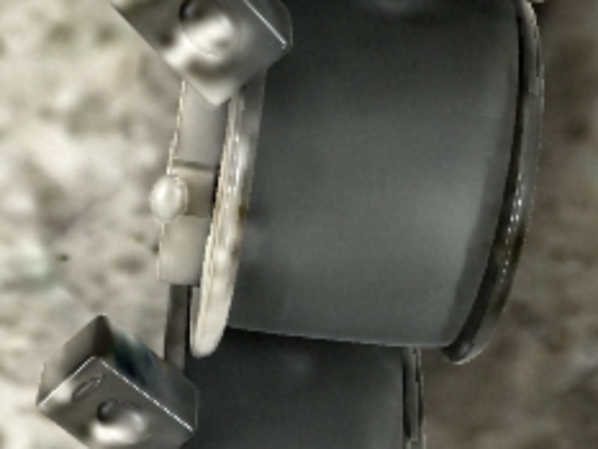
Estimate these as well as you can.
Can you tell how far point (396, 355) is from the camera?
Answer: ~5 in
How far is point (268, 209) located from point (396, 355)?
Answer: ~1 in
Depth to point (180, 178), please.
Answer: ~4 in
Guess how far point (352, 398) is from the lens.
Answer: ~5 in
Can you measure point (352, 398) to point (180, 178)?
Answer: ~1 in
